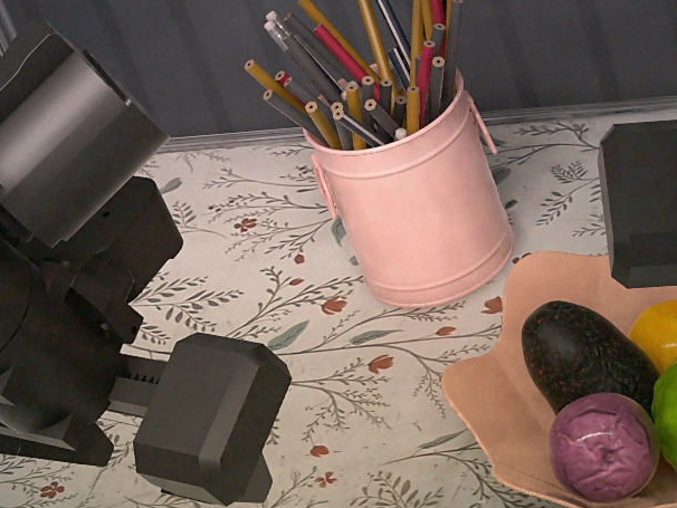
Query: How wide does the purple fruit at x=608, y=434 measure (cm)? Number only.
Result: 5
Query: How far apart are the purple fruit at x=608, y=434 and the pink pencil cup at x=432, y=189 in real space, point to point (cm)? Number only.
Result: 27
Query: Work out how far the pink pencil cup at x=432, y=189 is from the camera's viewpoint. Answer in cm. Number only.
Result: 141
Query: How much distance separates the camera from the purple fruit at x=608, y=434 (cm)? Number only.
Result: 119
